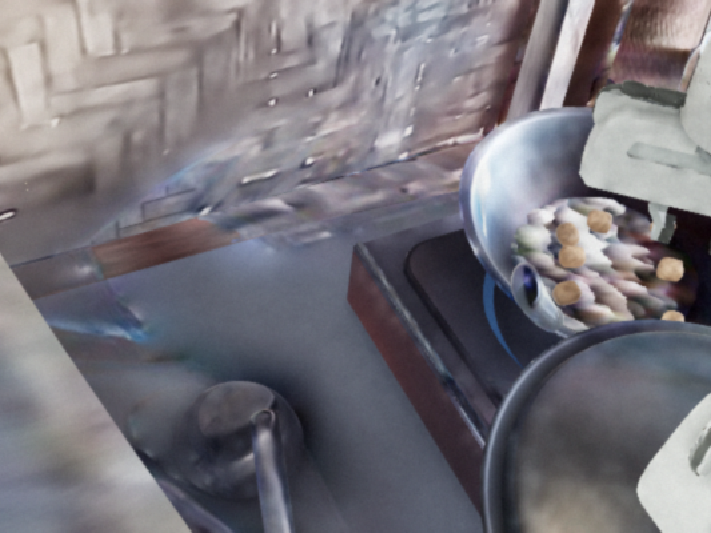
> Looking at this photo, is the metal pan at 550,145 or the spot at 254,240 farther from where the picture was taken? Tell me briefly.
The spot at 254,240 sits farther back.
> What's the 3D distance the spot at 464,273 to the spot at 623,131? Tell me briefly.
My estimate is 0.207 m.
> What's the spatial distance between the spot at 254,240 and the metal pan at 550,145? Tell me briefly.
Straight line: 0.320 m.
> Hey, which is nearer the camera, the spot at 282,336 or the dark grey metal fixture at 248,429? Tell me briefly.
That's the dark grey metal fixture at 248,429.
> What's the camera's distance to the spot at 279,369? Tell me briefly.
The depth is 0.940 m.
